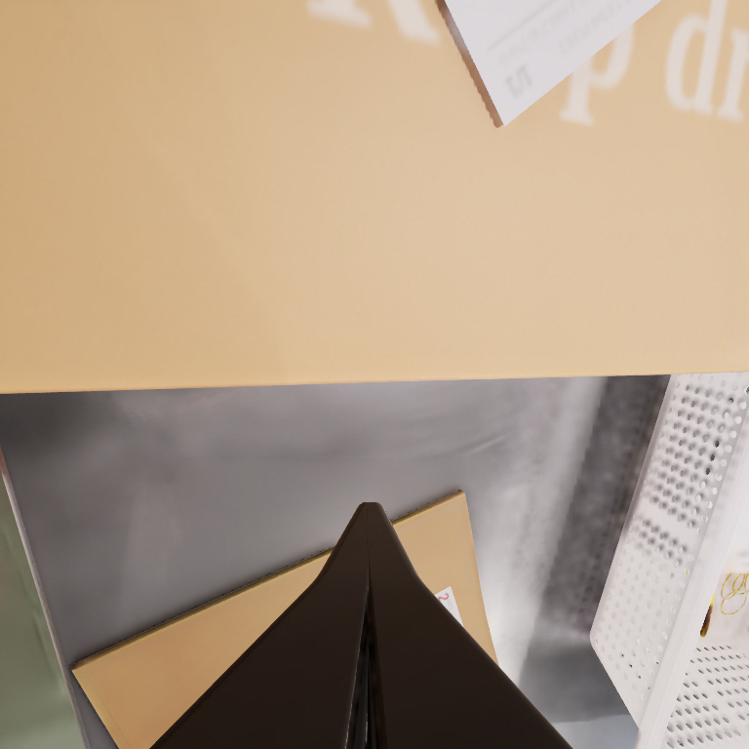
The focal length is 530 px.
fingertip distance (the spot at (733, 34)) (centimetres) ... 16.7
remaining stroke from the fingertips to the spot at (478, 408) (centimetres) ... 28.8
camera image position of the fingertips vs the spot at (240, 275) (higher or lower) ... lower
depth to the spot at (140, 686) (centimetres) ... 37.9
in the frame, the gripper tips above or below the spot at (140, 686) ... above
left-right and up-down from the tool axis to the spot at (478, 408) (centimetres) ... 8.4 to the right and 14.1 down
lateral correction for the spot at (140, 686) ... left
